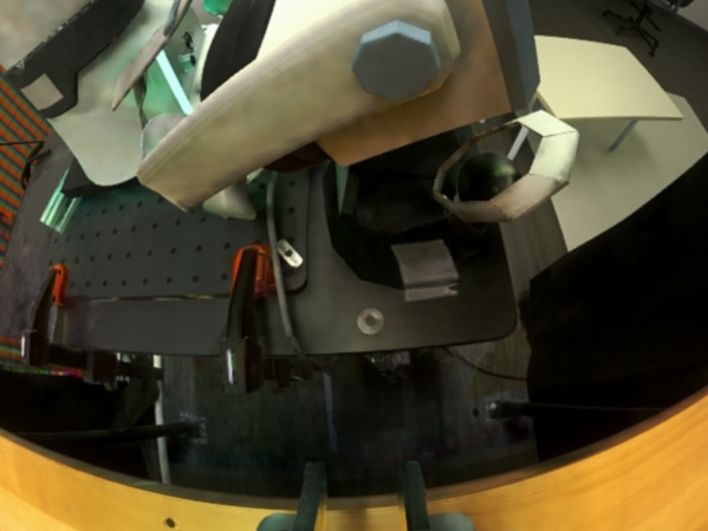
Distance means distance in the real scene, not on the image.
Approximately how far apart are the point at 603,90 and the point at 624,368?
932 mm

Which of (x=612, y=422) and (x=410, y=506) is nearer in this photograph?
(x=410, y=506)

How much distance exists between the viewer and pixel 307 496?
3.50 inches

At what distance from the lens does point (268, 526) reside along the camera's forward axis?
0.251 ft

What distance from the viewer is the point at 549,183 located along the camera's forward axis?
0.136 meters

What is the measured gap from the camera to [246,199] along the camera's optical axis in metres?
0.204

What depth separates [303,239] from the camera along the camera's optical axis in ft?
0.788

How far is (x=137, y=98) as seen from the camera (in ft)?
0.482

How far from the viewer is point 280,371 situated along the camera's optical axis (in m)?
0.268

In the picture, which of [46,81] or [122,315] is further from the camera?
[122,315]

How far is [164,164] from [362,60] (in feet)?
0.242

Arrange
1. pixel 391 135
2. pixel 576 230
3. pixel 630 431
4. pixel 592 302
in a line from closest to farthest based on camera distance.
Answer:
pixel 391 135
pixel 630 431
pixel 592 302
pixel 576 230

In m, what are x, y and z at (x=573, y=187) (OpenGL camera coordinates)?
(0.955, 0.337, -1.200)

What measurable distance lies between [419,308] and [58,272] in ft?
1.149

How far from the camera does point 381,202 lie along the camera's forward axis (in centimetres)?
26.1

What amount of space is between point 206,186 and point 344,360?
3.219ft

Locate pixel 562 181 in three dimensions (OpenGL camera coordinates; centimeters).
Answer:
(9.8, 3.9, -13.2)
